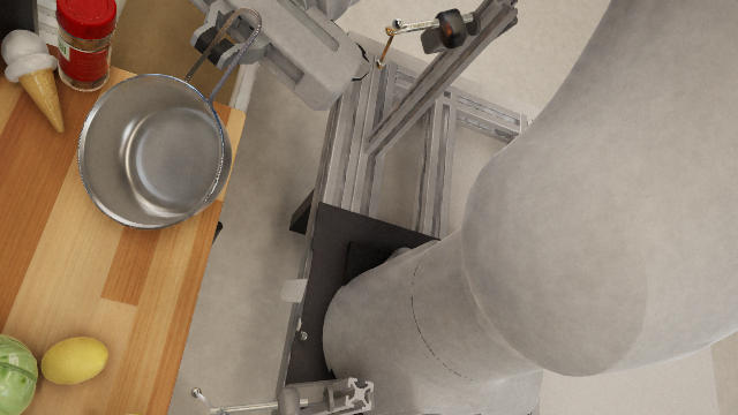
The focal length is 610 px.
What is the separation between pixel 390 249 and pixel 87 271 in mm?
277

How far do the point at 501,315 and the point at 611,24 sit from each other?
0.403 ft

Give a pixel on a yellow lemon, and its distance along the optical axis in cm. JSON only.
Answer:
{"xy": [87, 353], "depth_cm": 45.7}

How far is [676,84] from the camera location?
211mm

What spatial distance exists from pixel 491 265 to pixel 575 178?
4.6 cm

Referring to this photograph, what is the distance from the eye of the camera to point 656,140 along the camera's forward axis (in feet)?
0.683

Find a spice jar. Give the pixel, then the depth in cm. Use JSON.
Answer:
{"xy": [75, 66], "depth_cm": 53.0}

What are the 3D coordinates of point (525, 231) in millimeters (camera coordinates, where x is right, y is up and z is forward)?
(56, -8, 218)

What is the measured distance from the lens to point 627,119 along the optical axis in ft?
0.705

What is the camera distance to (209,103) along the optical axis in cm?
49.0

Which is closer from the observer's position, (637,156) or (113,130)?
(637,156)

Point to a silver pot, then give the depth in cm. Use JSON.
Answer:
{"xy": [159, 148], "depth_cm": 54.7}

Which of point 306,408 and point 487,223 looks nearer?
point 487,223

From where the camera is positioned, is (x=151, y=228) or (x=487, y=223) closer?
(x=487, y=223)

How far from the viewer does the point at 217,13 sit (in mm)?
508

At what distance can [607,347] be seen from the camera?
8.40 inches

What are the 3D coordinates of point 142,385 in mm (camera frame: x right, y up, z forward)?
(-183, -144, 493)

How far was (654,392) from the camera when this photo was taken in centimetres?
72.7

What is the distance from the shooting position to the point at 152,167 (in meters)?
0.548

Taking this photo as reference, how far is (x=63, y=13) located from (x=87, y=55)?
0.150ft
